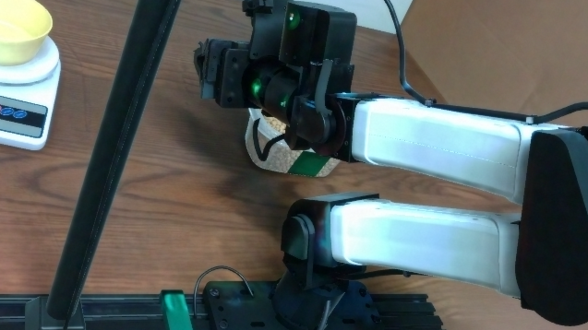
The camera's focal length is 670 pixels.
**Camera-wise, pixel (513, 7) or pixel (306, 282), which is closer?**
pixel (306, 282)

**Pixel (542, 29) and pixel (56, 247): which one is nearer to the camera?**
pixel (56, 247)

**In this photo, does pixel (390, 121) lie less than 30 centimeters from the point the shot was taken from? Write 1 for yes and 0 for no.**
0

